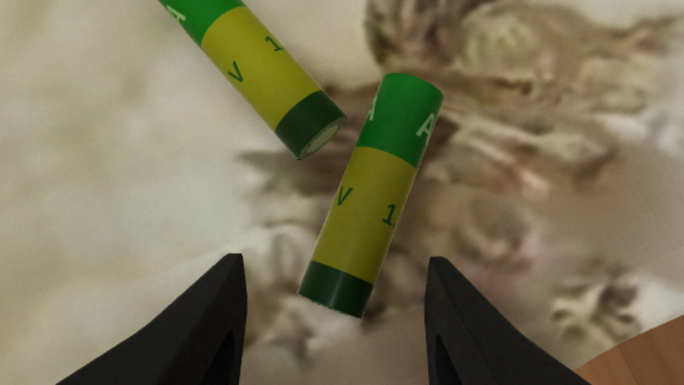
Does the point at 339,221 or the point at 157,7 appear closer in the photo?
the point at 339,221

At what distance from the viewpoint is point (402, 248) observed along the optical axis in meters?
0.126

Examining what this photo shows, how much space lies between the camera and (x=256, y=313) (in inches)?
4.84

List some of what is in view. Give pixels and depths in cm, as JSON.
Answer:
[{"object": "green-yellow battery", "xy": [329, 266], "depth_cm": 11.2}]

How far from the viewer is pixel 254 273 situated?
12.5 centimetres

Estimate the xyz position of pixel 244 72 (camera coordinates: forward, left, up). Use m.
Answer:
(0.120, 0.020, 0.025)

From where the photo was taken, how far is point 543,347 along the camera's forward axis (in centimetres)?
12.3

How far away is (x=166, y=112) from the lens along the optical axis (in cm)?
13.1

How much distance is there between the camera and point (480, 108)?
13.2 cm

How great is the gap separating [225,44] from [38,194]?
53 mm

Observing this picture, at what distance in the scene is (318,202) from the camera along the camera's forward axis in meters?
0.128

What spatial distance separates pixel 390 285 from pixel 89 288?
6.4 cm

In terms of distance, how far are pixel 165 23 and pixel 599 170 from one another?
104mm

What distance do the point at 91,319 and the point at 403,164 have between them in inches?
2.86

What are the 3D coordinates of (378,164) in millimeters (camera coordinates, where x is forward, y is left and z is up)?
(115, -7, 6)

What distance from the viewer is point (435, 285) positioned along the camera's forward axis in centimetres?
10.5

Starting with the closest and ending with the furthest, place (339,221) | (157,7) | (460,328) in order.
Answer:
1. (460,328)
2. (339,221)
3. (157,7)
